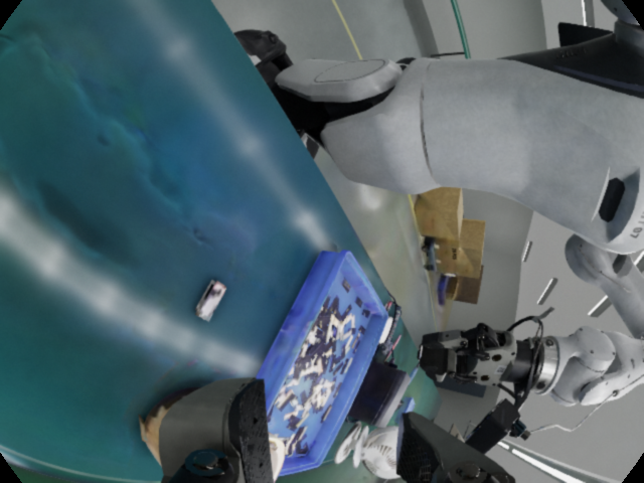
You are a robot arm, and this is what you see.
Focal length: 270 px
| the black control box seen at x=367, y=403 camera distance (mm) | 531 |
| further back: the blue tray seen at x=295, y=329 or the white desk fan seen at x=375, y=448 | white desk fan |
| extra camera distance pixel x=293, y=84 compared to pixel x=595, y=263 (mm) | 232 |
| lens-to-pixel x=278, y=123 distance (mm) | 278 |
